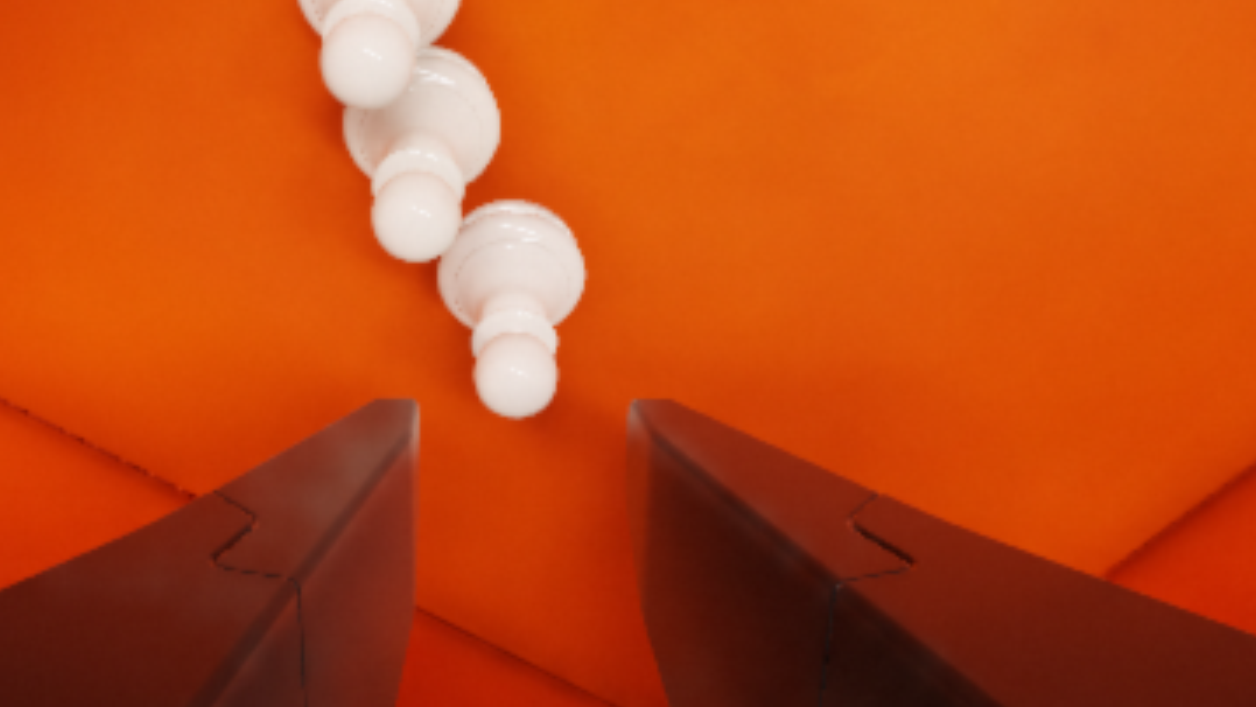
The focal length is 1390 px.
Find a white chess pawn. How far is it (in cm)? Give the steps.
Location: (519, 243)
Endpoints: (467, 325), (583, 281)
Size in the image = sqrt((583 - 467)^2 + (325 - 281)^2) = 124 px
Actual size ≈ 1.4 cm
Distance from the camera = focal length * actual size / size in the image = 1390 * 1.4 / 124 = 15.7 cm
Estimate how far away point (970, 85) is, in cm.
14.4
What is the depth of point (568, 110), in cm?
14.5
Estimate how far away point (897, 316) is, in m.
0.16
